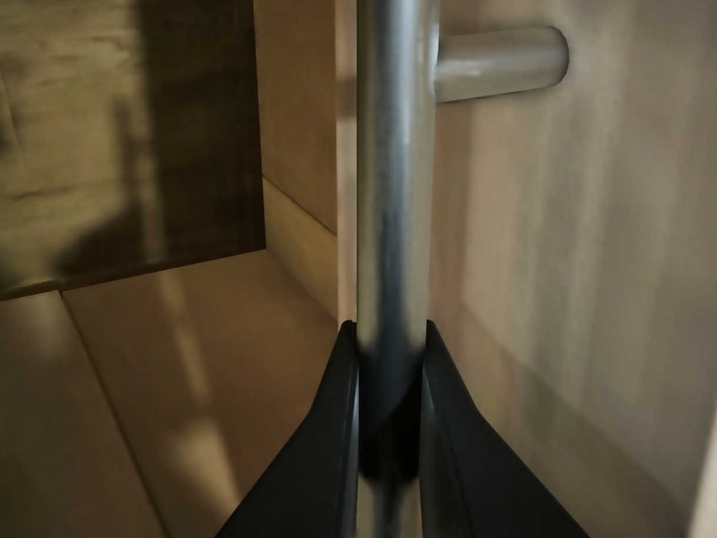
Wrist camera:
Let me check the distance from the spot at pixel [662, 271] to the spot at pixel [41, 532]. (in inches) 19.6 inches.
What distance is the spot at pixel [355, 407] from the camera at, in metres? 0.135 metres.
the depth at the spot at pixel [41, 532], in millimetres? 524 millimetres.
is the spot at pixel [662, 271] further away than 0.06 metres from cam Yes.
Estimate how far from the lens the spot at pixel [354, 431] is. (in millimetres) 136 millimetres.
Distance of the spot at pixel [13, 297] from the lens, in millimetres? 928 millimetres.
